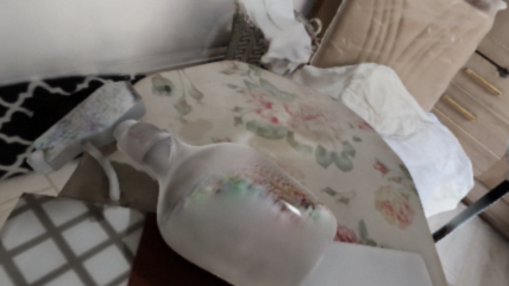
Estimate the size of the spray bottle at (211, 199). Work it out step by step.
Physical span: about 14.4 cm
Endpoints: (142, 158), (318, 263)
Span in the image = sqrt((318 - 142)^2 + (263 - 158)^2) = 205 px
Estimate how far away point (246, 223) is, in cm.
20.2
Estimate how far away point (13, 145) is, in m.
1.171
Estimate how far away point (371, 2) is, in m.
0.990
